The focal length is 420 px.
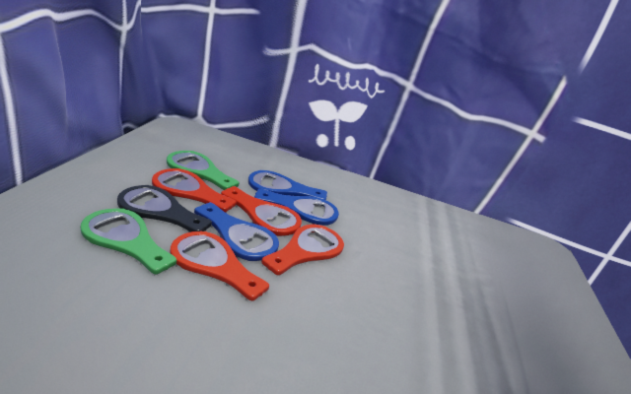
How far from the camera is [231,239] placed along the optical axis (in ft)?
1.254

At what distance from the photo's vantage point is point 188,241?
0.367 m

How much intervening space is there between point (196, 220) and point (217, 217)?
2.0 cm

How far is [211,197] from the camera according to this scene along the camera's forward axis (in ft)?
1.427

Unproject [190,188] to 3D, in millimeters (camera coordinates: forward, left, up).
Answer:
(442, 131, 9)

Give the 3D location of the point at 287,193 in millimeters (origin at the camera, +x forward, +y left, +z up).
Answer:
(483, 32, 4)

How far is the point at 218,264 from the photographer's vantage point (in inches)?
13.82

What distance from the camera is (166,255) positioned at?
34.5 centimetres

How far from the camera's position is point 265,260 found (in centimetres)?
36.9

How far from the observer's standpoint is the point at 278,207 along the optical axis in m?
0.450

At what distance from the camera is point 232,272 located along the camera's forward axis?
34.6 cm

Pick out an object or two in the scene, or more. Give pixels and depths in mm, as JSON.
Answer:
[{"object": "red bottle opener", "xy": [224, 261], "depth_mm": 356}, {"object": "blue bottle opener", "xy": [235, 234], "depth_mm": 391}, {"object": "black bottle opener", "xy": [168, 203], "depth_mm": 410}, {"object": "green bottle opener", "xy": [128, 240], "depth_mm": 350}]

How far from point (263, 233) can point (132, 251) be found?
0.117 meters

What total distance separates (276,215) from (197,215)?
8.0cm

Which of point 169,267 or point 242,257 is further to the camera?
point 242,257

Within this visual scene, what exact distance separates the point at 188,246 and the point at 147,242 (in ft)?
0.110

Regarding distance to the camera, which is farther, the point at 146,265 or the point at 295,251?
the point at 295,251

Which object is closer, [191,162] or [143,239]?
[143,239]
